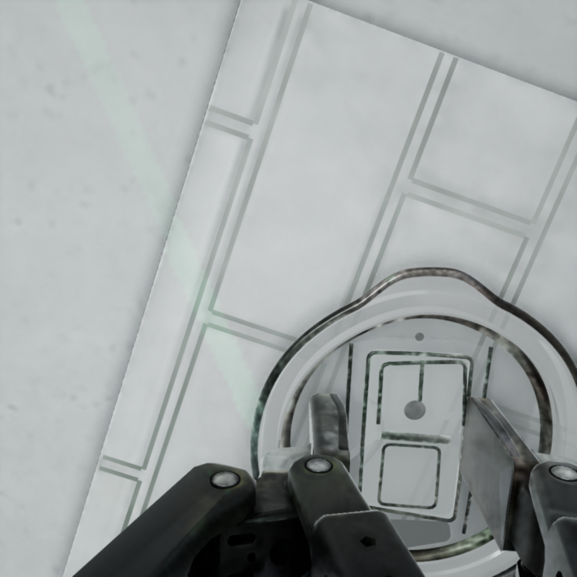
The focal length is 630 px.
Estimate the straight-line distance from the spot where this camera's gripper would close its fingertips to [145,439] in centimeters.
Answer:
6.9

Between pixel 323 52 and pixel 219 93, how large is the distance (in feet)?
0.09

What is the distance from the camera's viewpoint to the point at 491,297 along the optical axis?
155 millimetres

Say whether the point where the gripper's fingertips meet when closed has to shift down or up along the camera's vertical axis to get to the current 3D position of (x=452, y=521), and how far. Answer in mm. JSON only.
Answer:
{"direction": "down", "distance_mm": 27}

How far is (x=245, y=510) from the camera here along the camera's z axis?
114 mm

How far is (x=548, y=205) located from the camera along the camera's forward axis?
0.16 m

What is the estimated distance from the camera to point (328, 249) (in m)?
0.16

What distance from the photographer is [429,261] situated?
16.2 cm

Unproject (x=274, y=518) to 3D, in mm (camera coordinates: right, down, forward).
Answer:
(-3, 43, 117)

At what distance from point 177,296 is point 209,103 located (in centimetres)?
4.9

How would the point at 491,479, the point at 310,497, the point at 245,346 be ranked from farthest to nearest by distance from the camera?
the point at 245,346 → the point at 491,479 → the point at 310,497

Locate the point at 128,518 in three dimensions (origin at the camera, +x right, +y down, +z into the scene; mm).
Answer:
(-45, 65, 179)

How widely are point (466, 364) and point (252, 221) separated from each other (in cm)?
6.7

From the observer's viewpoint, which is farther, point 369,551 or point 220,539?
point 220,539

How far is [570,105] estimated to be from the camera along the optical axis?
15.3cm

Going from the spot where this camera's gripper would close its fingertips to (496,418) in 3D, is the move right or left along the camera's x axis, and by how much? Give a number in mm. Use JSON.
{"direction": "right", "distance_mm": 20}

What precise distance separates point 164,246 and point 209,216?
0.047ft

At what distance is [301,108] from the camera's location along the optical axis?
153 mm

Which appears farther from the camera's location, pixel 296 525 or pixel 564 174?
pixel 564 174

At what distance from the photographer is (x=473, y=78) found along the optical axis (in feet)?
0.50

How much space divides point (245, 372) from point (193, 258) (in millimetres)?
34

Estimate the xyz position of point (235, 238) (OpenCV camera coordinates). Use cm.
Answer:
(-1.3, -1.3, 16.0)

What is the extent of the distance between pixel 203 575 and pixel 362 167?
98mm

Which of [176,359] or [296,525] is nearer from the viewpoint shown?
[296,525]

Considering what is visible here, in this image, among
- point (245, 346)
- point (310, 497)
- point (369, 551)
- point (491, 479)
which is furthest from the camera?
point (245, 346)

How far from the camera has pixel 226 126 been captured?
15.4cm

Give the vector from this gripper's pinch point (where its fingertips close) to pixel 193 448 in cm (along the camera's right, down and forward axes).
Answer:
(-5.6, 0.7, 0.3)
